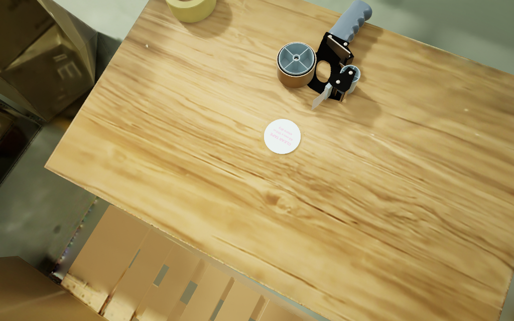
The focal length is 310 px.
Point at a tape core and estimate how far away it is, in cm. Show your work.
Location: (297, 83)
Edge pixels: (276, 64), (315, 64)
Size in pixels = 315 - 276 = 39 px
Physical size ~ 7.8 cm
Depth = focal length * physical size / size in pixels = 310 * 7.8 / 39 = 62.0 cm
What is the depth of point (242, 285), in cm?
115.2
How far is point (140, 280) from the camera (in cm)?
118.6
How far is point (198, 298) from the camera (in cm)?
115.3
